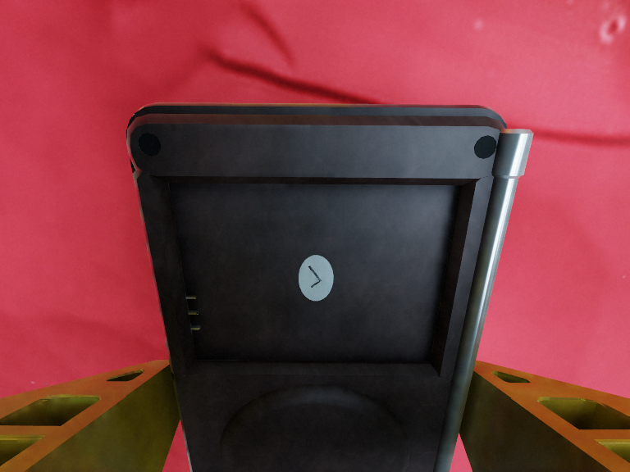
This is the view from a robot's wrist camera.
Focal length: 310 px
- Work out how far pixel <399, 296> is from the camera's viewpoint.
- 6.6 centimetres, roughly.
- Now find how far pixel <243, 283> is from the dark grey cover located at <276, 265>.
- Just about 0.8 centimetres.
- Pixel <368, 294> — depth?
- Estimated at 6.6 centimetres.
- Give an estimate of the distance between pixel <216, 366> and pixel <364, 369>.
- ~3.3 centimetres
